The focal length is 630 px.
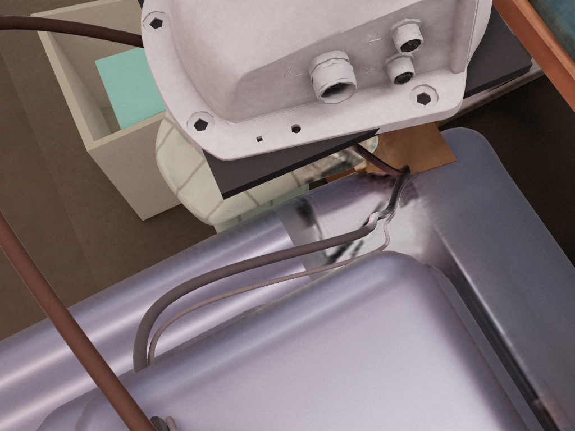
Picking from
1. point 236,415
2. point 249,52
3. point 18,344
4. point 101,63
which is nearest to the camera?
point 236,415

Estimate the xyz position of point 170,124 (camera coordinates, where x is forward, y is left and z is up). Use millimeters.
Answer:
(706, 130, 101)

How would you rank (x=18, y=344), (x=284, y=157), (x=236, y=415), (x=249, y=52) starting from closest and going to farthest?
(x=236, y=415) < (x=249, y=52) < (x=284, y=157) < (x=18, y=344)

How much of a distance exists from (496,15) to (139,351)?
11.58 inches

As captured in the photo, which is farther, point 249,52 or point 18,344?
point 18,344

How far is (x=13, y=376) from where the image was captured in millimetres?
675

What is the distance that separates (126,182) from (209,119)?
2.162ft

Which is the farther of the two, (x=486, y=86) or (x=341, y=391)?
(x=486, y=86)

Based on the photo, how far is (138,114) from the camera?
92.9 cm

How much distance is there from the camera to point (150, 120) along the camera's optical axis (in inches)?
35.06

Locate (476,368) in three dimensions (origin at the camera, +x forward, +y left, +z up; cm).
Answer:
(30.7, -9.2, -7.4)

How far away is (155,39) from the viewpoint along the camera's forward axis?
0.40 metres

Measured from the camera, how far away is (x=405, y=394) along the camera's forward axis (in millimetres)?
299

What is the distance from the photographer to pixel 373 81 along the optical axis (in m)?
0.37

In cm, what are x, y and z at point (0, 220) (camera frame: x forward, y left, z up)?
(30.4, 13.7, -0.2)

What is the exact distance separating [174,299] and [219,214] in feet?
0.88

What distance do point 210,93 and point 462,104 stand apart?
35.28 inches

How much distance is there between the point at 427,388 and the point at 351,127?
0.504 feet

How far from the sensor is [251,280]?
0.71m

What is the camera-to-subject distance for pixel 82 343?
0.917ft

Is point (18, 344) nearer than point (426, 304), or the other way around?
point (426, 304)

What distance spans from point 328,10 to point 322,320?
0.498ft

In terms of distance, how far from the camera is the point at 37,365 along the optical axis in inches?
26.68
